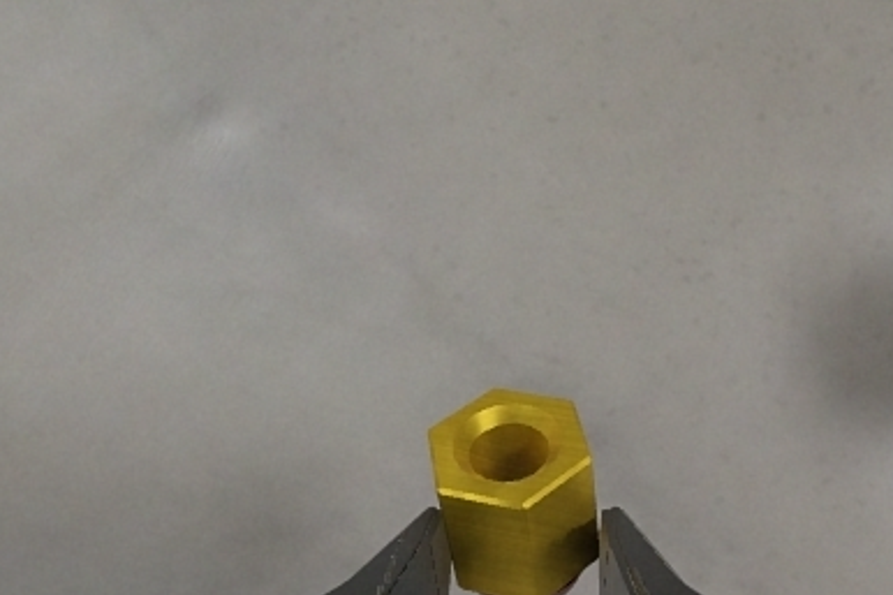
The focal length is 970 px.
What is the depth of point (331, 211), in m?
0.271
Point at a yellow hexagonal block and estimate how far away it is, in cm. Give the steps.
Pixel: (486, 489)
Edge pixels: (440, 511), (594, 486)
Size in the image = sqrt((594 - 440)^2 + (511 - 486)^2) = 156 px
Real size ≈ 2.2 cm
Depth = focal length * real size / size in the image = 970 * 2.2 / 156 = 13.7 cm
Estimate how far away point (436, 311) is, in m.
0.268
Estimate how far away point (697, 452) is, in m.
0.264
